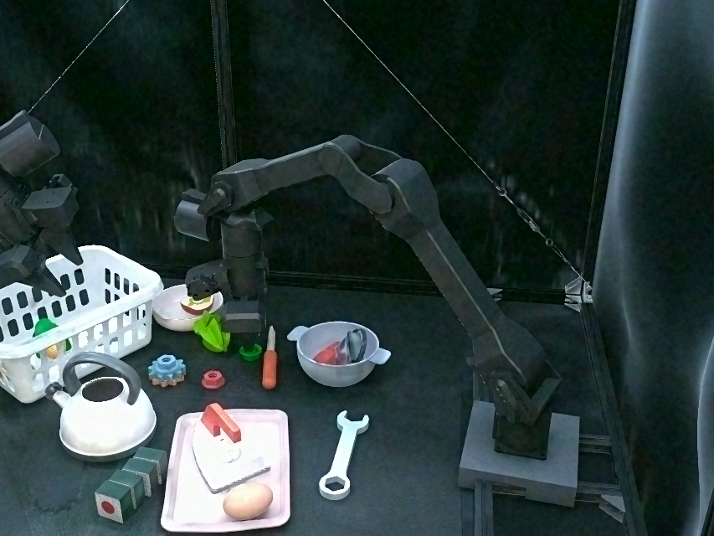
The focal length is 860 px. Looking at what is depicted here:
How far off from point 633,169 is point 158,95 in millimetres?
749

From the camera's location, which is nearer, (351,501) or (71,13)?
(351,501)

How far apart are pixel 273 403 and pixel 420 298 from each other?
37.6cm

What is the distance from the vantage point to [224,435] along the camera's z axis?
1106 mm

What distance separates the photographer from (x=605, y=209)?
4.462 ft

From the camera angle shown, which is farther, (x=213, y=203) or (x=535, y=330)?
(x=535, y=330)

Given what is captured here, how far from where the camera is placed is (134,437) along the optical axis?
1108mm

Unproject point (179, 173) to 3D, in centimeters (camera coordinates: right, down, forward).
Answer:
(-30.2, -16.0, 146.0)

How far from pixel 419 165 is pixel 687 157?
1.048 ft

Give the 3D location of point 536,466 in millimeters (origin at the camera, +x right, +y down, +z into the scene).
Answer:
(219, 243, 1059)

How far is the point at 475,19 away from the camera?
50.58 inches

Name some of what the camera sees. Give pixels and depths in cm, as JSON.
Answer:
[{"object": "white toy iron", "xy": [213, 443], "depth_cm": 109.1}, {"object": "dark green toy", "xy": [112, 506], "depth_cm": 99.9}, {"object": "white kettle", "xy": [113, 402], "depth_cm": 110.1}, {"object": "toy spanner", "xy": [346, 430], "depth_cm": 114.9}]

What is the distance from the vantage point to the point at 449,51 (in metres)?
1.311

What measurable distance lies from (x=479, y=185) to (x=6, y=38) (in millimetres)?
803

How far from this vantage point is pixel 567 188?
4.568 ft

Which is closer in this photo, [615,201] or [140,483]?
[140,483]

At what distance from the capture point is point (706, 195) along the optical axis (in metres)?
1.025

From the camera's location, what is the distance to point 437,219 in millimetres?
1043
